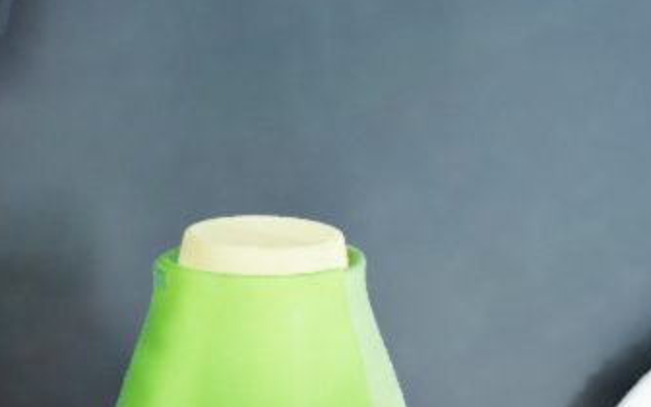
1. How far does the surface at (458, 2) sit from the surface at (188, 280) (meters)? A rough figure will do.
Estimated: 0.10 meters.
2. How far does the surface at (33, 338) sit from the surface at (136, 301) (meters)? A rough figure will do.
Estimated: 0.02 meters.
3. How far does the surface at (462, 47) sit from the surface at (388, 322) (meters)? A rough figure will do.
Estimated: 0.05 meters.
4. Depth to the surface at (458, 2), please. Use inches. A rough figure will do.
It's roughly 10 inches from the lens.
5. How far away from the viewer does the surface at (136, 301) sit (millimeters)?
I'd say 249 millimeters.
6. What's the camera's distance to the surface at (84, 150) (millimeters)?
Roughly 246 millimeters.
